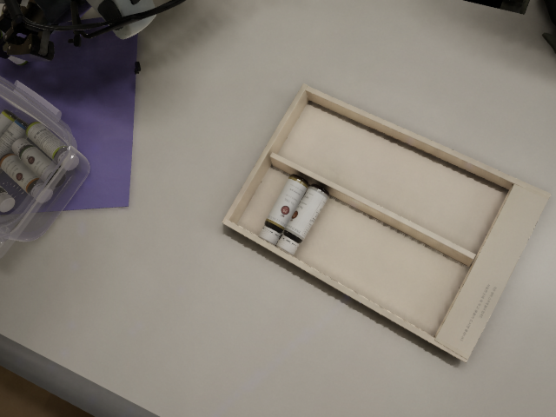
- real distance the wooden tray seen at (380, 217) to the clear plastic container seen at (3, 123): 446 mm
- real distance the white bottle seen at (284, 208) to the surface at (400, 164): 136 mm
- real distance the surface at (503, 153) to the surface at (422, 151): 83 mm
- real distance the surface at (95, 216) to the surface at (472, 281): 432 mm
- real distance the surface at (195, 155) to the surface at (374, 278): 254 mm
